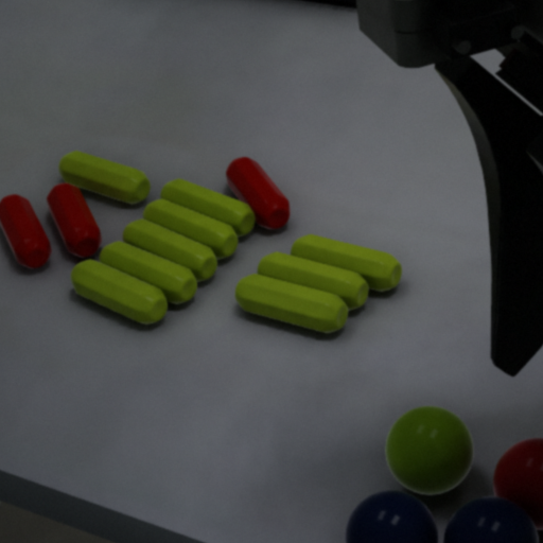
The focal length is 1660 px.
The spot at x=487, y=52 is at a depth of 901 mm.
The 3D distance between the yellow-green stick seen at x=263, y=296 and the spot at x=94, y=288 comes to 80 mm.
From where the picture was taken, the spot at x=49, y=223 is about 823 mm away.
